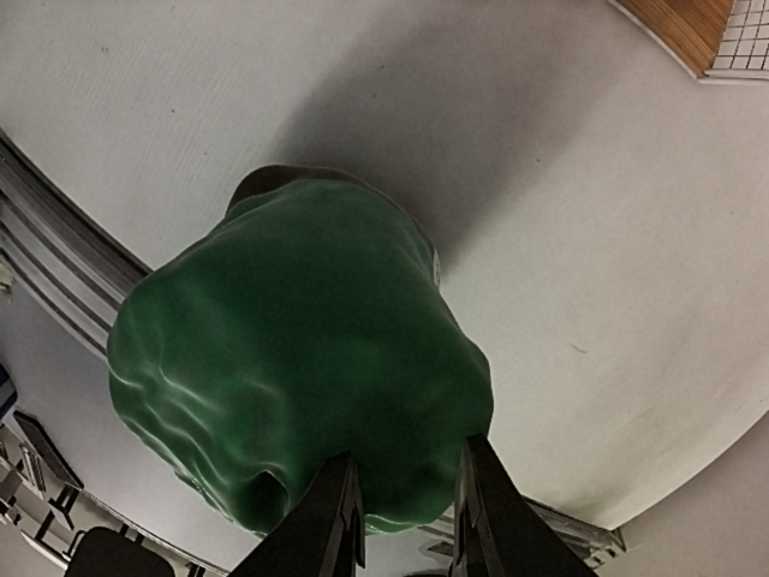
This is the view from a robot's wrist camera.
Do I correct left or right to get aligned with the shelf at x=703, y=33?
right
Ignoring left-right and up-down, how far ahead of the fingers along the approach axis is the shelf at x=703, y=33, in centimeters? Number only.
12.7
